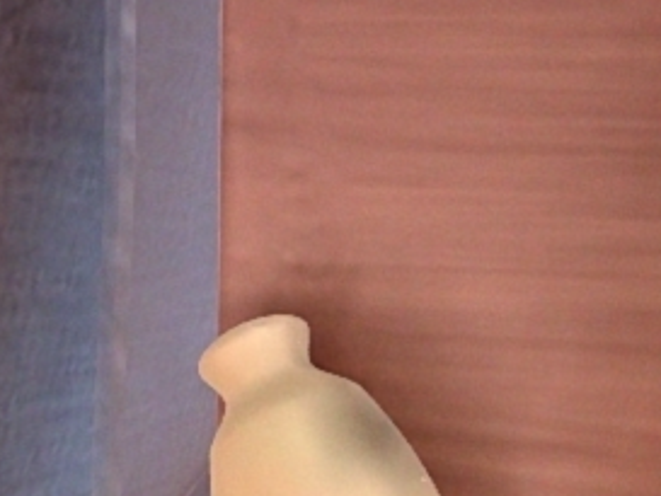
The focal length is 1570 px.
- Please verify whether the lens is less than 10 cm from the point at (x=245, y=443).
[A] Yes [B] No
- [B] No
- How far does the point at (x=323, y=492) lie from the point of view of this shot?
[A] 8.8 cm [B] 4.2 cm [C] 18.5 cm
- [C] 18.5 cm
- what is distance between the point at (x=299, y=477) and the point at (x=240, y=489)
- 0.8 cm
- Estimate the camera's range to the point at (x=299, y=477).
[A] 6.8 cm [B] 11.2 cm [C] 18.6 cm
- [C] 18.6 cm
